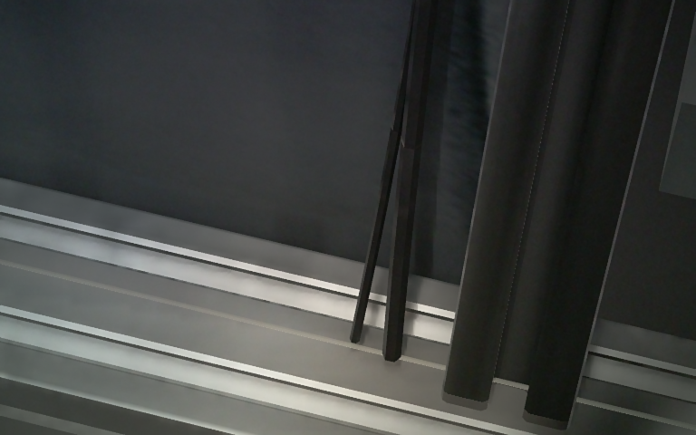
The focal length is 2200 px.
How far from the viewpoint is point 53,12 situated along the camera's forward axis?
0.49 meters

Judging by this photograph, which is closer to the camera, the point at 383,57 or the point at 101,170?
the point at 383,57

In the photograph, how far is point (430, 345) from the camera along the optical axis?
1.680ft

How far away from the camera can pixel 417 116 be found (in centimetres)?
44.5

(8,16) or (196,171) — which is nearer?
(8,16)

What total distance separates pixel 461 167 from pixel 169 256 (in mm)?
77

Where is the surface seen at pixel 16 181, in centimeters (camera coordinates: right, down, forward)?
(-8.1, -0.9, 53.8)

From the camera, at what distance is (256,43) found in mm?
484

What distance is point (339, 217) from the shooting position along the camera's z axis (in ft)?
1.75

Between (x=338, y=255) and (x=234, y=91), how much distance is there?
6.7 centimetres

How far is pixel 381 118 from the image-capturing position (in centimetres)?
49.6

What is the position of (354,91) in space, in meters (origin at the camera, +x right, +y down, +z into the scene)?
(0.002, -0.028, 0.490)

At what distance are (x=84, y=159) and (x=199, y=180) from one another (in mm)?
29

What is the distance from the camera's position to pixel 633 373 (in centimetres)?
52.0

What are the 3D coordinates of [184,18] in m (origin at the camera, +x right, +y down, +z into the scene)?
(-0.036, -0.043, 0.482)

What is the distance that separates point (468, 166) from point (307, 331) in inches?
2.11

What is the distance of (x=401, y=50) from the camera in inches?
18.73

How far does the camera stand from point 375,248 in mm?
481

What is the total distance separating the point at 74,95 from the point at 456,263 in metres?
0.10

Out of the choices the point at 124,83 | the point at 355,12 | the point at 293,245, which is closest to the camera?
the point at 355,12

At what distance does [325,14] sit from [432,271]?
0.10 metres

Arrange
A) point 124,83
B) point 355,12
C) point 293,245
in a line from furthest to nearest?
point 293,245
point 124,83
point 355,12

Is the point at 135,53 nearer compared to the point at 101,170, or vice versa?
the point at 135,53
